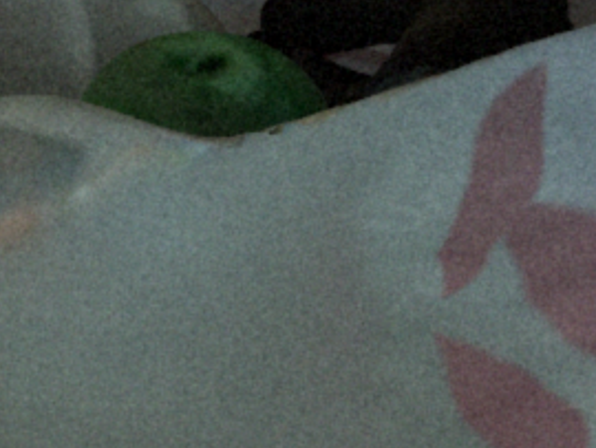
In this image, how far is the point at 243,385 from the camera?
67.6 cm

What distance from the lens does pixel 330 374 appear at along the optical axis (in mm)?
671

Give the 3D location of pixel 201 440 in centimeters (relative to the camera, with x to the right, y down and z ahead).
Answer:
(-2.4, 5.4, 69.0)

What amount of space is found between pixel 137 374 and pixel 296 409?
40mm

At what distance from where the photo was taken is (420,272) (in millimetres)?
657

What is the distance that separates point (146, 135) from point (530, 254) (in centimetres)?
9.7

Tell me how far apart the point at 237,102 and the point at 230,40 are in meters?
0.03

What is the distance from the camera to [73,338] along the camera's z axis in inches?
27.05

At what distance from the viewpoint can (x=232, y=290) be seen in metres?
0.66

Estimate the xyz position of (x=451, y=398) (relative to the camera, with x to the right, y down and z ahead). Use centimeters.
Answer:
(3.8, 4.3, 67.7)

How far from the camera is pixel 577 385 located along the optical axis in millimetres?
684

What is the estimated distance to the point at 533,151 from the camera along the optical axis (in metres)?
0.65

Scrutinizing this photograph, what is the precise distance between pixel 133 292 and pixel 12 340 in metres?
0.04

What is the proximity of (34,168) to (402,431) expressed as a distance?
113mm

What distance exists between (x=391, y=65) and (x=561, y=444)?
6.39 inches

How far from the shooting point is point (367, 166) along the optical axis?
0.64 metres

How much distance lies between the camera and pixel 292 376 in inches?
26.48

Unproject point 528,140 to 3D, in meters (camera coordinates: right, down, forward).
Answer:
(0.054, -0.020, 0.645)
